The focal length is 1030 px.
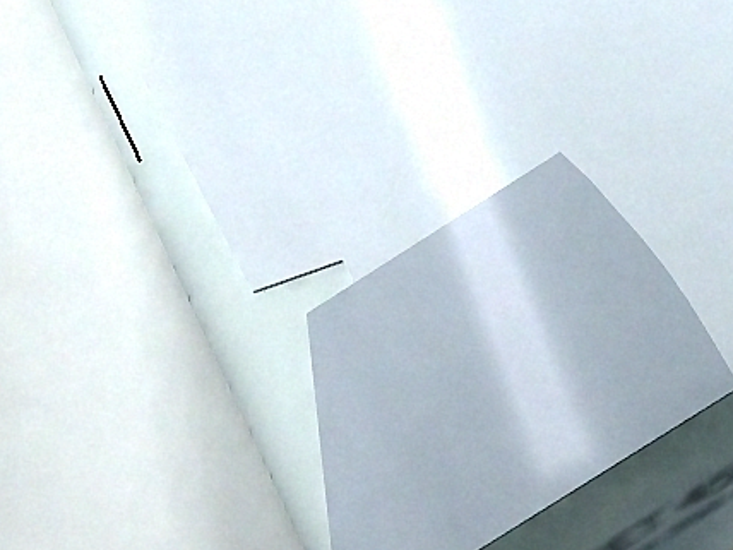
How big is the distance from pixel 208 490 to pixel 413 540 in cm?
2.4

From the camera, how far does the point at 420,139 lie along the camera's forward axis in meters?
0.14

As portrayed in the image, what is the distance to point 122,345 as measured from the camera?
5.10 inches

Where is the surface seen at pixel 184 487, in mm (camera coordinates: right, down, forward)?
(-20, 24, 117)

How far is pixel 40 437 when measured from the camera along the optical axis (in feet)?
0.36

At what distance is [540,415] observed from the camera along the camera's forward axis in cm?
11.8

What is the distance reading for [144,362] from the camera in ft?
0.42

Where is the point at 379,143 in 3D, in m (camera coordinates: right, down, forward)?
(0.002, -0.018, 0.148)

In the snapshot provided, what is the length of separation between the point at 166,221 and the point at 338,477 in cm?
5.2

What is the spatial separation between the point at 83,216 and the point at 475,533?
0.230 ft

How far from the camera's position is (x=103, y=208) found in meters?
0.15

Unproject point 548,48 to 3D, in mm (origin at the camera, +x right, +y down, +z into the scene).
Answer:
(25, -31, 145)

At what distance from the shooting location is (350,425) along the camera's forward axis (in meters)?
0.13

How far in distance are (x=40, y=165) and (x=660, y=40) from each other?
0.09 meters

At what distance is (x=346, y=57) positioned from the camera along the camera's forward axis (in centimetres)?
15.8

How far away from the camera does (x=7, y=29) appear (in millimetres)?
173
